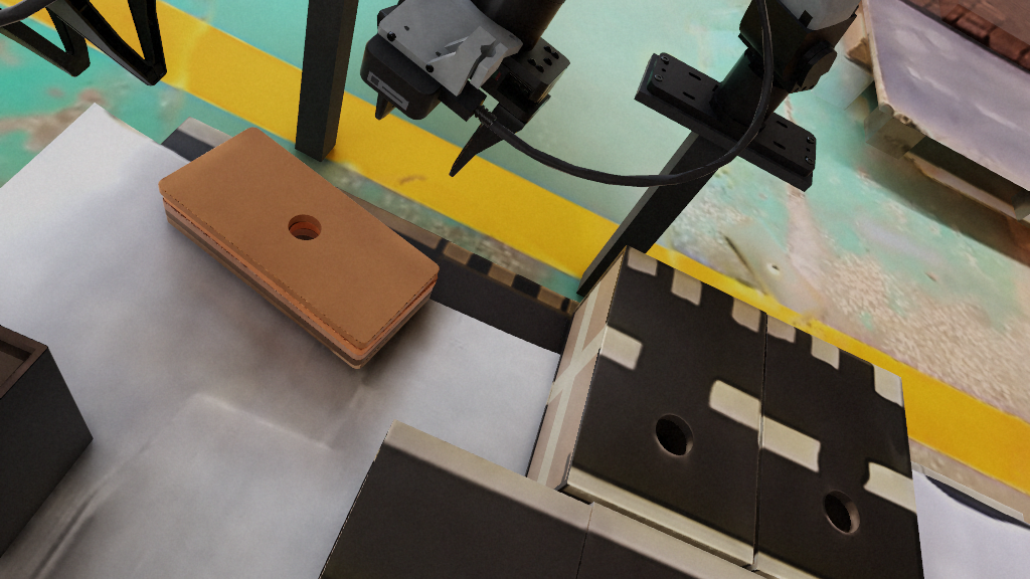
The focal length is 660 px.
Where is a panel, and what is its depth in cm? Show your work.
Position in the image: (353, 243)
Endpoints: (203, 154), (403, 310)
Span in the image = √((403 - 203)² + (310 - 154)²) = 254 px
Real span ≈ 20.6 cm
Depth = focal length · real span / span in the image = 660 · 20.6 / 254 = 53.5 cm
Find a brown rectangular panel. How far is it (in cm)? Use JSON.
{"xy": [282, 299], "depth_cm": 50.7}
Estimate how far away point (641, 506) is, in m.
0.417
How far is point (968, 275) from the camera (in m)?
1.361
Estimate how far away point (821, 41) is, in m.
0.588
